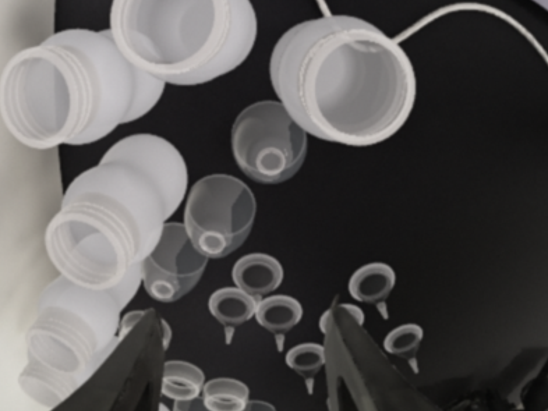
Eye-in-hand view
[request] How far is the point at <375, 0> from the clear dome cap near <275, 159>? Give it in centimetres. Return JSON.
[reply] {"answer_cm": 11.3}
[request] When you look at this picture and think about how far things are from the camera, which would you say is nearer, the bottle near <103, 209> or the point at <409, 233>? Return JSON.
[reply] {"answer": "bottle near <103, 209>"}
[request] Can you tell how far the clear dome cap near <275, 159> is from the camera? Give it in centimetres. Return JSON.
[reply] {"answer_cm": 17.2}
[request] From the camera's viewpoint, is the point at <233, 347> closer in than the point at <133, 368>? Return JSON.
[reply] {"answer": false}
[request] Depth of the point at <485, 116> from the viewer? Give it in centimetres. Return JSON.
[reply] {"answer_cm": 21.1}
